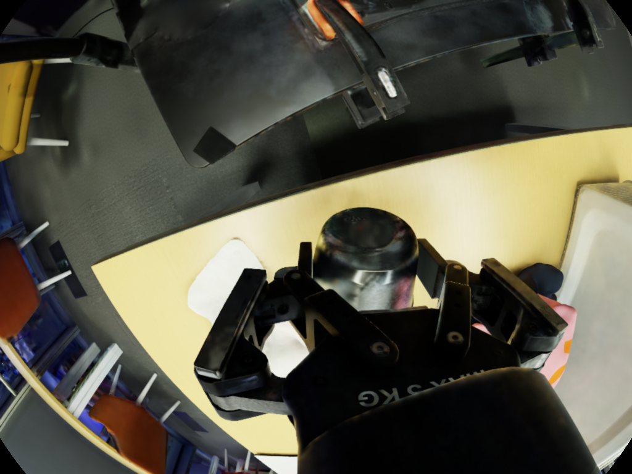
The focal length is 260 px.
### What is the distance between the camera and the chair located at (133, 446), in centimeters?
Maybe 95.2 cm.

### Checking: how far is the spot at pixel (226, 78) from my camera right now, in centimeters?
Around 17.0 cm.

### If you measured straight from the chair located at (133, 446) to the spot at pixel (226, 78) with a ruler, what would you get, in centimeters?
Around 197.9 cm, point to point.

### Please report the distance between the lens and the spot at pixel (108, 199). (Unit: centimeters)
101.0 cm.

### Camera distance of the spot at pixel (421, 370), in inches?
Roughly 2.7 in.

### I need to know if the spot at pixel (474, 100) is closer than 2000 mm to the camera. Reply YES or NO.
YES

